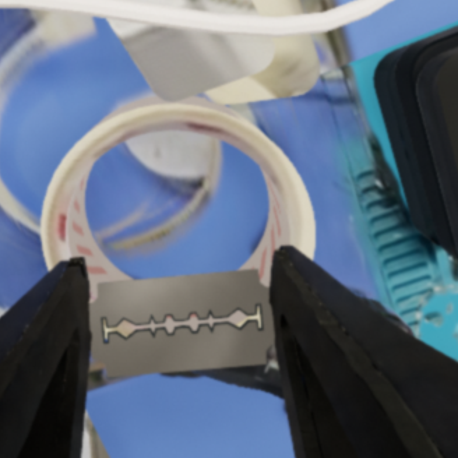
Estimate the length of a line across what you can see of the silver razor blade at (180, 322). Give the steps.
Physical size ≈ 2.1 cm
Endpoints: (176, 276), (185, 371)
Apparent size = √((185 − 176)² + (371 − 276)²) = 95 px
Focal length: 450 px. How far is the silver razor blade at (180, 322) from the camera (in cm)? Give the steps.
Depth = focal length × physical size / apparent size = 450 × 2.1 / 95 = 9.9 cm
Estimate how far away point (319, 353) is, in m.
0.063
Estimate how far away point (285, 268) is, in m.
0.081
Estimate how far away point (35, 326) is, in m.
0.067
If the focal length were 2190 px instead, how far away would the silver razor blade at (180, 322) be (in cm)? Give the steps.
Depth = focal length × physical size / apparent size = 2190 × 2.1 / 95 = 48.4 cm
